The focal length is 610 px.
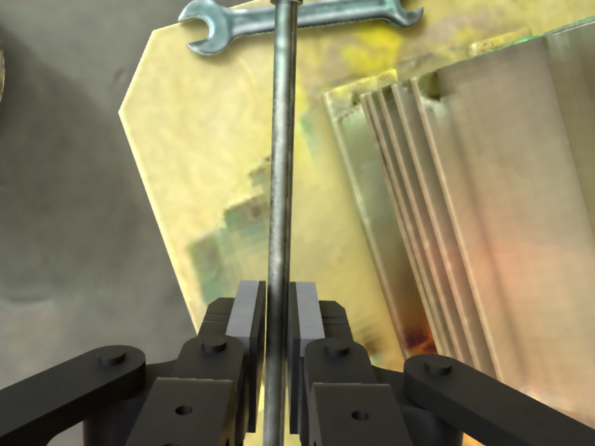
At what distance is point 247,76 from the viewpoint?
0.750ft

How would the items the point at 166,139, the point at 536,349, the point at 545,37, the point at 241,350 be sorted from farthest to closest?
the point at 166,139 → the point at 536,349 → the point at 545,37 → the point at 241,350

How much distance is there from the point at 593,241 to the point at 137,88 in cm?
15.2

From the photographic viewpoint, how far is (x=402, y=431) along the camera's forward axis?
8.4 cm

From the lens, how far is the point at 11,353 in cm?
24.5

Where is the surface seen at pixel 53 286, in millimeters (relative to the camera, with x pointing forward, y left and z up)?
(251, 101, -26)

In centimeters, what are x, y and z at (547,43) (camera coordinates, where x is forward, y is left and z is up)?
(14.6, -5.9, 4.3)

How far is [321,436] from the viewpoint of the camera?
8.2cm

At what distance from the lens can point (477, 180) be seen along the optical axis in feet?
0.566

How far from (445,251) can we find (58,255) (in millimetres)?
159

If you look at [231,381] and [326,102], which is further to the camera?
[326,102]

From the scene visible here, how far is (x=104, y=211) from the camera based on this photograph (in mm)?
258

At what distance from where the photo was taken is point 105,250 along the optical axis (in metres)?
0.258

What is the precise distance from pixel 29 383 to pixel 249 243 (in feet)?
0.437

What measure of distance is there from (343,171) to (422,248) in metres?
0.055

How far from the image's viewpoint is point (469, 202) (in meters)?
0.175
